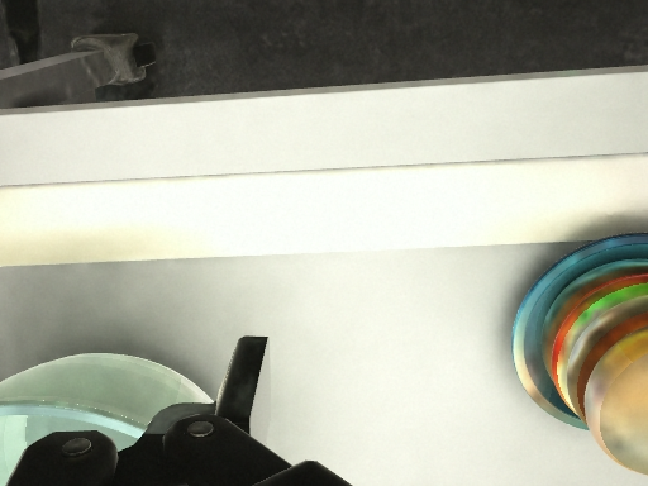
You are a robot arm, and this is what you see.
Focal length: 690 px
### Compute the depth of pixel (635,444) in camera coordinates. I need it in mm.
242

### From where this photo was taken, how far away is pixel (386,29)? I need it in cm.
101.3

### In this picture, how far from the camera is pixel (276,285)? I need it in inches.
11.9

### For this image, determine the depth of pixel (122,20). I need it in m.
1.023

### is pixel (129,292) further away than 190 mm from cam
Yes.

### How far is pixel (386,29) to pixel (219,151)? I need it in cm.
79.4

